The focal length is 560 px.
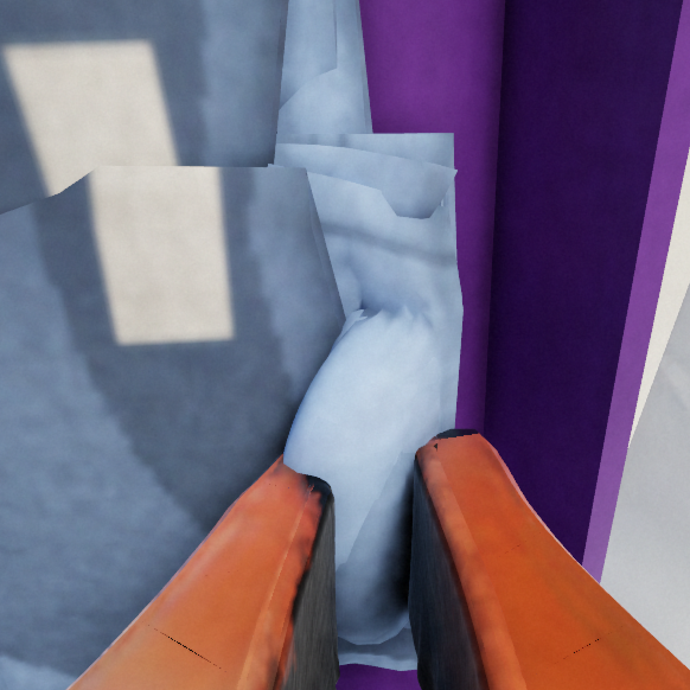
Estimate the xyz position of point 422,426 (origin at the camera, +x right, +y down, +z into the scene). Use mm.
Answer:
(9, 10, 65)

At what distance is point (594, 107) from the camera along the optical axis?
0.089 metres

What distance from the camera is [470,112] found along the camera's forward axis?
4.14 inches

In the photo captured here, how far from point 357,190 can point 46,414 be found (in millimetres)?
44

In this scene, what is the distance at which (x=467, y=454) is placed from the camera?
6.3cm

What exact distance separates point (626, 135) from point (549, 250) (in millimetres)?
24

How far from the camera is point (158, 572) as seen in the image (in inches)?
3.05

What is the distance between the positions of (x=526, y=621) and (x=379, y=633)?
3.7cm

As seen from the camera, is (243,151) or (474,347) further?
(474,347)

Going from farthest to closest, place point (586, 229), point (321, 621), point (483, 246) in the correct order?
point (483, 246)
point (586, 229)
point (321, 621)

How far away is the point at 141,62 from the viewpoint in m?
0.057

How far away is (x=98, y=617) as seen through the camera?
0.259 ft

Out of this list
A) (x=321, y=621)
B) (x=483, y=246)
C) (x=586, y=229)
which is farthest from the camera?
(x=483, y=246)

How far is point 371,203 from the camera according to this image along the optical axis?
0.065 metres

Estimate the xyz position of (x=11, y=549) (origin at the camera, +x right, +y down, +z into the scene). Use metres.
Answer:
(-0.043, 0.026, 0.072)

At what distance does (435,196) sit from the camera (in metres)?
0.064

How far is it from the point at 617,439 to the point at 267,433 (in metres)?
0.071

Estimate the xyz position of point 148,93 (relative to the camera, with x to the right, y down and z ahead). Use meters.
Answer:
(-0.019, -0.025, 0.058)

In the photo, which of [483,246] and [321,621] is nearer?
[321,621]

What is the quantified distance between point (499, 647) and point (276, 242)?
0.045 meters

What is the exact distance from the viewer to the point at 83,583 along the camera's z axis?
76mm

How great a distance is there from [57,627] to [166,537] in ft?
0.071
